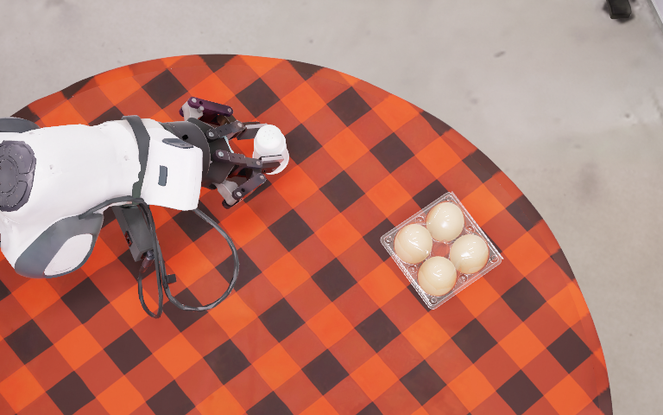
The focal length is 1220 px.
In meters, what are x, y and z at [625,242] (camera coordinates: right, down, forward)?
(0.549, 0.065, 2.282)

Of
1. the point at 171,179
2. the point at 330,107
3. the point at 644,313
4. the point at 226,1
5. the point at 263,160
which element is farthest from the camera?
the point at 226,1

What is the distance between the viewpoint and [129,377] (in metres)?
1.42

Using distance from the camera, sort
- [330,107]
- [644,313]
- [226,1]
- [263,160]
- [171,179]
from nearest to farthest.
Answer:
[171,179] < [263,160] < [330,107] < [644,313] < [226,1]

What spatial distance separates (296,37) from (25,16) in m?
0.52

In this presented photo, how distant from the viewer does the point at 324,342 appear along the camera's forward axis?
1.44 metres

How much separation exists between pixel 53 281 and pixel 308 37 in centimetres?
105.4

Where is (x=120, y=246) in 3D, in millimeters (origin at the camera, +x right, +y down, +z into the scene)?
(-253, 47, 1466)

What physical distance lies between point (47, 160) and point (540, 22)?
1.46 metres

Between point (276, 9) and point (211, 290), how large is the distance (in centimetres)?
105.2

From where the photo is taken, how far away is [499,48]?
238.8 centimetres

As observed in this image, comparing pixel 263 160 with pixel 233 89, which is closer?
pixel 263 160

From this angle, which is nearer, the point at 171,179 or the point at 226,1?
the point at 171,179

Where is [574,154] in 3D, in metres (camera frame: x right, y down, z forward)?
(0.463, -0.101, 2.329)

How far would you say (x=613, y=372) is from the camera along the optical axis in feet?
7.24

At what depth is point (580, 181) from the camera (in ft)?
7.59

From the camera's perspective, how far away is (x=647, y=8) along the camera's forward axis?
7.979 feet

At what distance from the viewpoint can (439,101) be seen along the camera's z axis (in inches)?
92.43

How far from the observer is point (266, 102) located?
1.53 metres

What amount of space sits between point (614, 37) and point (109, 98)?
4.044 feet

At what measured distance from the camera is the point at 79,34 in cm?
235.0

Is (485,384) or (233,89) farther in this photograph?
(233,89)

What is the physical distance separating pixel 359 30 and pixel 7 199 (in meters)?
1.32
